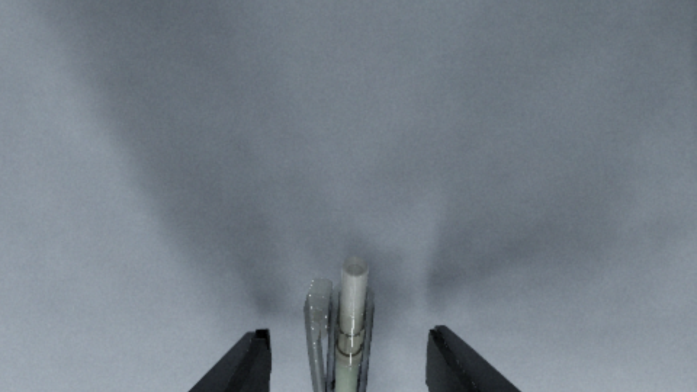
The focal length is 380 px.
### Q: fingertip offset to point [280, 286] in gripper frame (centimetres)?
1.6 centimetres to the left, 1.3 centimetres up and 0.6 centimetres forward

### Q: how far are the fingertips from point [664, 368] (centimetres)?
9.9 centimetres

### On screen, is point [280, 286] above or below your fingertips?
above

